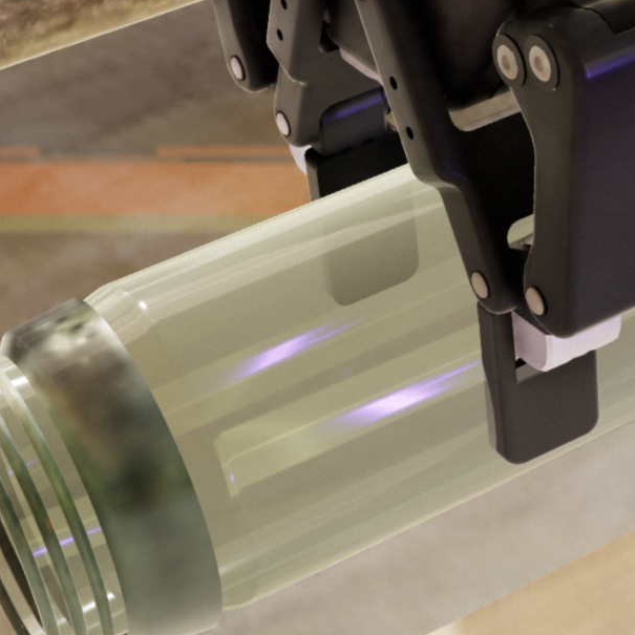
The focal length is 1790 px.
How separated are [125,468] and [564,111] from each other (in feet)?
0.328

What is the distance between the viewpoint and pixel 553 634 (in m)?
0.257

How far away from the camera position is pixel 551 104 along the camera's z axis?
272mm

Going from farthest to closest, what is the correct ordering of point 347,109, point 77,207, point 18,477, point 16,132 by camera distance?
point 16,132 > point 77,207 > point 347,109 > point 18,477

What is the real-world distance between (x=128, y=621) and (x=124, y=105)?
0.289m

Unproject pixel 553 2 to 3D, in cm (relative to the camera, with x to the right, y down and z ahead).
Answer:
(3.7, -4.9, 27.8)

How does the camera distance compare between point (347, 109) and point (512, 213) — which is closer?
point (512, 213)

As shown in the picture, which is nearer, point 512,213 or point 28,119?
point 512,213

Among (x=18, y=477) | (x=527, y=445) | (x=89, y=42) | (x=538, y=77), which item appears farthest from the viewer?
(x=89, y=42)

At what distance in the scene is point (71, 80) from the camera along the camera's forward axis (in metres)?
0.603

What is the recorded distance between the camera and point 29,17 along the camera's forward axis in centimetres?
40.2

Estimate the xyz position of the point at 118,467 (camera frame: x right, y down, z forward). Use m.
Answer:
(-0.035, 0.026, 0.311)

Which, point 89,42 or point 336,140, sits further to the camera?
point 89,42

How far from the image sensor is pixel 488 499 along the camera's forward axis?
0.408 metres

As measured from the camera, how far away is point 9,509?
0.307 meters

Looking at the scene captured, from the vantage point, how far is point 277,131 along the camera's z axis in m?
0.559

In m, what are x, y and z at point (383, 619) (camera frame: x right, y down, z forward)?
(0.014, 0.064, 0.379)

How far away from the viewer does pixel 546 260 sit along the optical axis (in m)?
0.292

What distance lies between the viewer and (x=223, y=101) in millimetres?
579

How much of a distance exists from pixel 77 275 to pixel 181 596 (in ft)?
0.647

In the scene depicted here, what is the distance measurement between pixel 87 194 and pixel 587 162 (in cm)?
28.9

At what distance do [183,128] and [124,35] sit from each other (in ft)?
0.250
